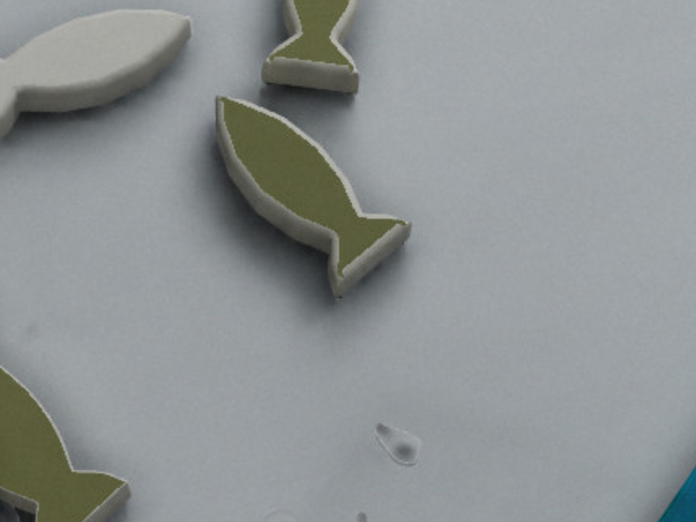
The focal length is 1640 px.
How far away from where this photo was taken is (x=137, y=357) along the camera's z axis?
0.376 meters

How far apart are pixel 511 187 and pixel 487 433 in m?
0.062

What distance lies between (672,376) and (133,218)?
0.429 feet

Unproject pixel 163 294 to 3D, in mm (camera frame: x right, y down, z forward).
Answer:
(-43, 8, 382)

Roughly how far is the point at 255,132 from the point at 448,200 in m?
0.049

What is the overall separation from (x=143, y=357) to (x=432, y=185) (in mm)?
81

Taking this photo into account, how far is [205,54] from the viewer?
1.341 ft

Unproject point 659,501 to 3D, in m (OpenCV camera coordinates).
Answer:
(0.069, 0.053, 0.369)

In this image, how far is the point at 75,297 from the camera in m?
0.381

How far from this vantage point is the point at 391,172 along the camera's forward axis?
0.398m

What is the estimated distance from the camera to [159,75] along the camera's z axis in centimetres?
40.6

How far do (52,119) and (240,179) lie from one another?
51 mm

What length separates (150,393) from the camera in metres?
0.373

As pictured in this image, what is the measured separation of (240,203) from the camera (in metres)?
0.393

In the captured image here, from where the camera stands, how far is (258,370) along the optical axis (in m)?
0.376

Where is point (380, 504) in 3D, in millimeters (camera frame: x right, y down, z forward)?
(7, 53, 365)

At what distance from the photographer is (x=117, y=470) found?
365 millimetres
